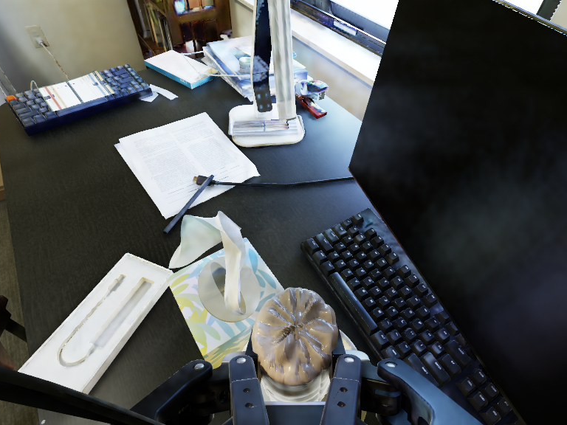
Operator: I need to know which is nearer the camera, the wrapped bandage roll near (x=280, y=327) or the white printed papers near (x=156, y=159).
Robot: The wrapped bandage roll.
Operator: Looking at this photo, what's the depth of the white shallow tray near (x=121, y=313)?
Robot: 19.7 in.
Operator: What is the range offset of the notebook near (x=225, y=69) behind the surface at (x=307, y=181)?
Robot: 10.3 in.
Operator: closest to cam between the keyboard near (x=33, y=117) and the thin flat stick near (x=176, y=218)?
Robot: The thin flat stick.
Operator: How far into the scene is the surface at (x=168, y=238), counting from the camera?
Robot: 23.6 in.
